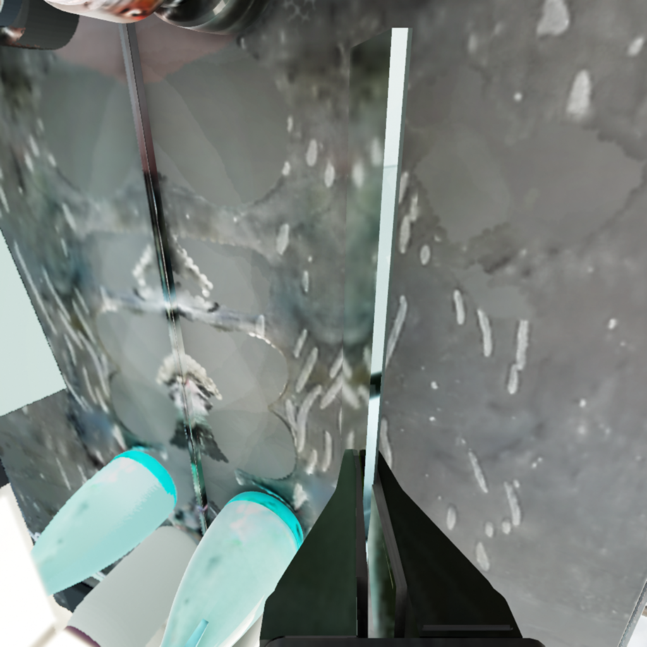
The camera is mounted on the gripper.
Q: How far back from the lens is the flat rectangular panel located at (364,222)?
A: About 146 millimetres
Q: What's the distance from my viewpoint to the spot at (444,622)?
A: About 101 millimetres
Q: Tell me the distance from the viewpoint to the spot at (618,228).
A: About 248 millimetres
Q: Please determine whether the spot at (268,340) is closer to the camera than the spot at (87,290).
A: No
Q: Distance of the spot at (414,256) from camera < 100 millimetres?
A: No
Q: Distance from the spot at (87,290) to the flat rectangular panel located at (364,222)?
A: About 238 millimetres
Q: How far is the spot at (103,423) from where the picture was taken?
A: About 341 millimetres
